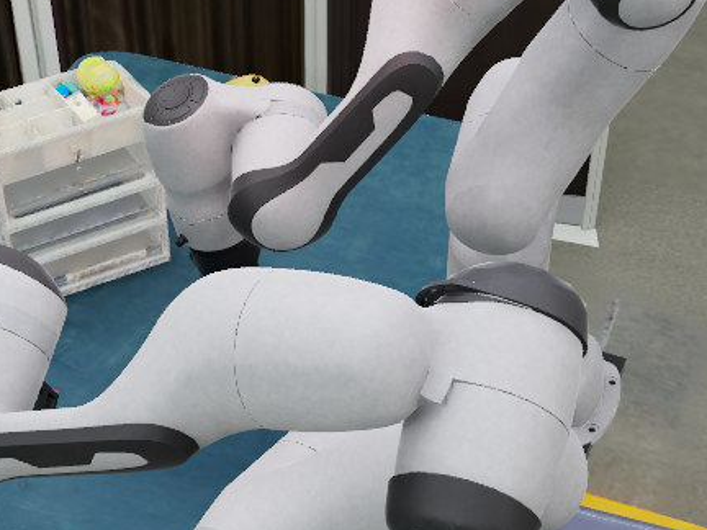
Tell me if the surface at (84,450) is beyond 2 m from the camera. Return a boolean.
False
What's the depth of the surface at (179,262) in this frame?
The camera is 2.20 m from the surface at (179,262).
Estimate the camera's range to the surface at (439,267).
2.20 m.
Distance of the surface at (63,345) from the lens?
It's roughly 2.08 m from the lens.
The surface at (339,485) or the surface at (100,349), which one's closer?
Should be the surface at (339,485).
Say how far the surface at (197,298) is from the surface at (339,485).
About 0.25 m.
